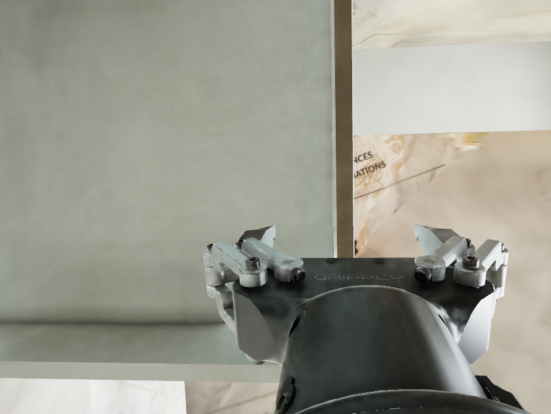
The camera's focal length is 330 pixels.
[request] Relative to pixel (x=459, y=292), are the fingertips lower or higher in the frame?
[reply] Higher.
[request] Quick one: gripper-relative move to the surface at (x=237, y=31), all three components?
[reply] Left by 11.6 cm, up by 17.5 cm and forward by 18.2 cm.
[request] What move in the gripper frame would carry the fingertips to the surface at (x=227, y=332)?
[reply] Left by 12.6 cm, down by 16.6 cm and forward by 11.1 cm.
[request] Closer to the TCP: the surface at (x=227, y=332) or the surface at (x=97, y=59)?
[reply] The surface at (x=227, y=332).
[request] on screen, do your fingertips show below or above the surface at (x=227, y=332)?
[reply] Above.
